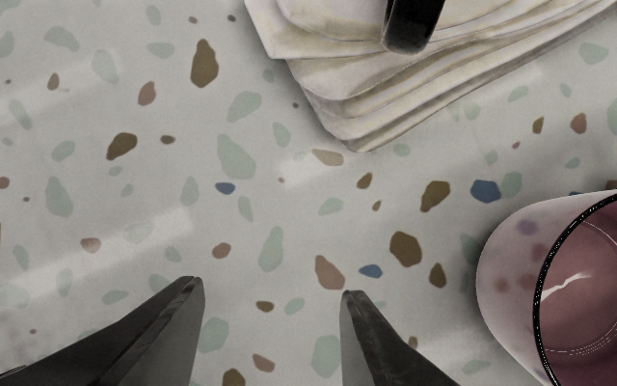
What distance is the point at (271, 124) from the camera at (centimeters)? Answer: 28.4 cm.
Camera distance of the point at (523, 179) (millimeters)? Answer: About 282 mm.
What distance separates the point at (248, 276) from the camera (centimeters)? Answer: 28.2 cm from the camera.
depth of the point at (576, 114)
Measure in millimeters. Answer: That's 283 mm.
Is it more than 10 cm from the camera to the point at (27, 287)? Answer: yes
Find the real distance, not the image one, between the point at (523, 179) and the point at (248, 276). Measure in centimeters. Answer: They're about 14.7 cm apart.
